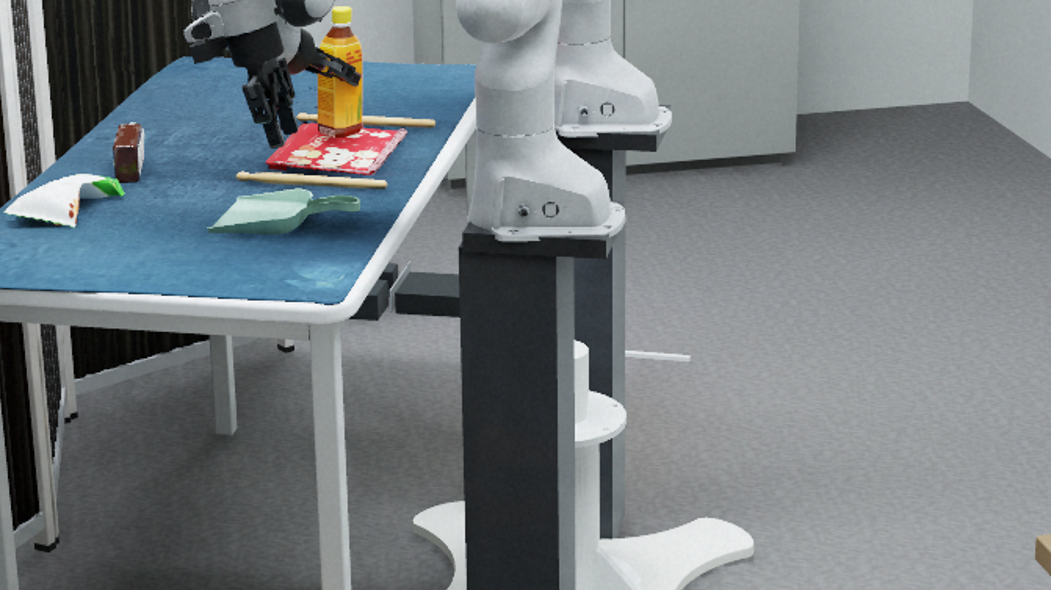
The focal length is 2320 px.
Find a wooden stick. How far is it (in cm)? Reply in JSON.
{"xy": [353, 182], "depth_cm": 350.5}
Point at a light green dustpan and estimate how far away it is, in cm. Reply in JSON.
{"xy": [256, 213], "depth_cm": 340.5}
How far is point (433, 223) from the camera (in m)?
5.55
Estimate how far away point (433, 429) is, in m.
4.42
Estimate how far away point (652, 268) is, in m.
5.22
